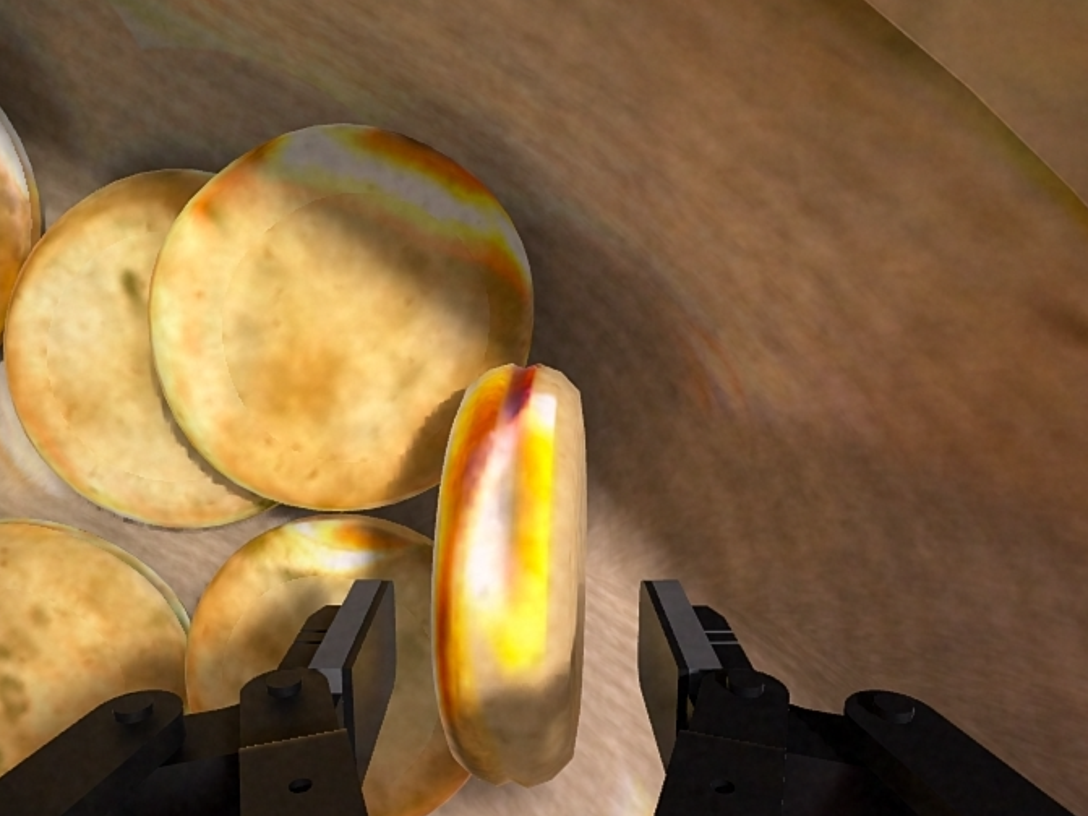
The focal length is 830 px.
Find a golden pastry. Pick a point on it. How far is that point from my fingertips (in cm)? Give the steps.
Where the fingertips would meet: at (516, 636), depth: about 15.8 cm
Golden pastry: at (501, 615), depth: about 15.1 cm
Forward = object depth - fingertip depth = 15.1 - 15.8 = -0.7 cm
Right of the fingertips: about -0.3 cm
Down from the fingertips: about -0.6 cm
Straight-line distance = sqrt(forward^2 + right^2 + down^2) = sqrt((-0.7)^2 + (-0.3)^2 + (-0.6)^2) = 1.0 cm
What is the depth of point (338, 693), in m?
0.125
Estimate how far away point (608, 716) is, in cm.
23.9
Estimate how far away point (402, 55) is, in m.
0.195
